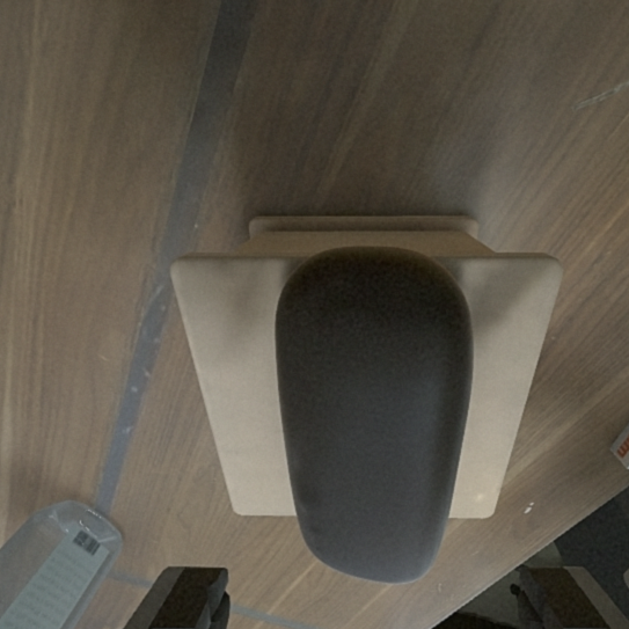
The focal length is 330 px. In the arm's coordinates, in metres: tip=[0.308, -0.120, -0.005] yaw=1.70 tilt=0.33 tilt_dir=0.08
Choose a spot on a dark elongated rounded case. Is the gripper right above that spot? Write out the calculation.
Dark elongated rounded case: pixel (403, 418)
Spot straight below the gripper: (370, 475)
Error right in the picture ≈ 0.009 m
Error up in the picture ≈ 0.026 m
Picture right, in the arm's axes = (cos(yaw), sin(yaw)) = (cos(1.70), sin(1.70)) = (-0.129, 0.992)
Picture up, in the arm's axes = (-sin(yaw), cos(yaw)) = (-0.992, -0.129)
Move = error right × picture right + error up × picture up = 0.009 × (-0.129, 0.992) + 0.026 × (-0.992, -0.129) = (-0.027, 0.006) m
Goal = tip + move = (0.308, -0.120) + (-0.027, 0.006) = (0.281, -0.114) m
Distance to move = √((-0.027)² + 0.006²) = 0.028 m
Lined up (within 0.02 m)? 0.028 ≥ 0.02, so no
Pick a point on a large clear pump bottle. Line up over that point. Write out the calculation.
Large clear pump bottle: pixel (67, 550)
Spot straight below the gripper: (370, 475)
Error right in the picture ≈ -0.287 m
Error up in the picture ≈ -0.237 m
Picture right, in the arm's axes = (cos(yaw), sin(yaw)) = (cos(1.70), sin(1.70)) = (-0.129, 0.992)
Picture up, in the arm's axes = (-sin(yaw), cos(yaw)) = (-0.992, -0.129)
Move = error right × picture right + error up × picture up = -0.287 × (-0.129, 0.992) + (-0.237) × (-0.992, -0.129) = (0.272, -0.254) m
Goal = tip + move = (0.308, -0.120) + (0.272, -0.254) = (0.580, -0.374) m
Distance to move = √(0.272² + (-0.254)²) = 0.372 m
Lined up to begin with (within 0.02 m)? 0.372 ≥ 0.02, so no
